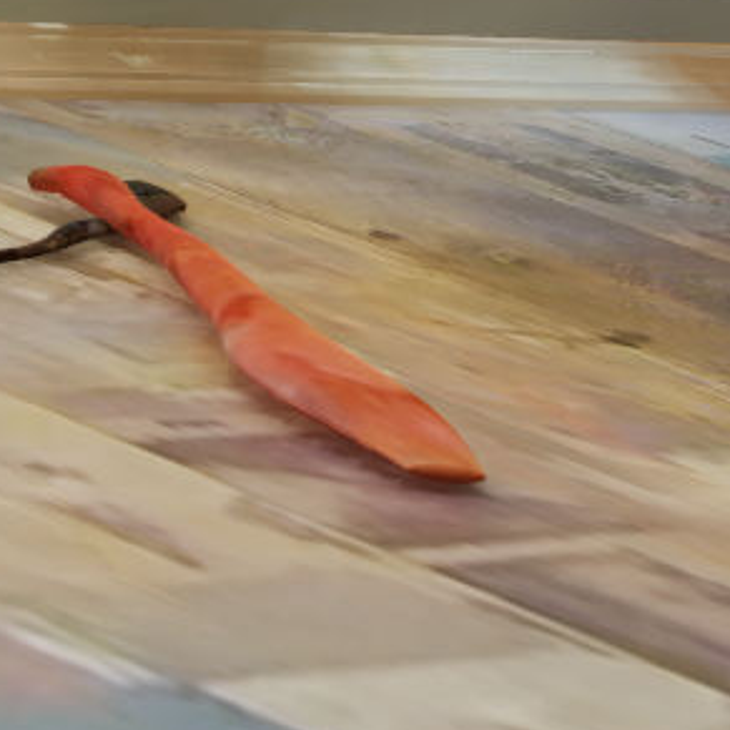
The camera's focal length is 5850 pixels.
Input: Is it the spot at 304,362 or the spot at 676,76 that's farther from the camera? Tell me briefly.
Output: Looks like the spot at 676,76.
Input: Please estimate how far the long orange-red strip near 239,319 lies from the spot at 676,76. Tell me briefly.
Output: Close to 2.5ft.
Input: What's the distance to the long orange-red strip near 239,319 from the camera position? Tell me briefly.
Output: Maybe 6.3ft.
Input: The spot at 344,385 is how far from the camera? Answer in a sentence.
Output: It's roughly 6.1ft from the lens.
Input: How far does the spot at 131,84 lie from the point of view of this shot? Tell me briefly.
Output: Maybe 7.8ft.
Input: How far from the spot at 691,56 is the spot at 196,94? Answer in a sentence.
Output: It comes to 1.1ft.
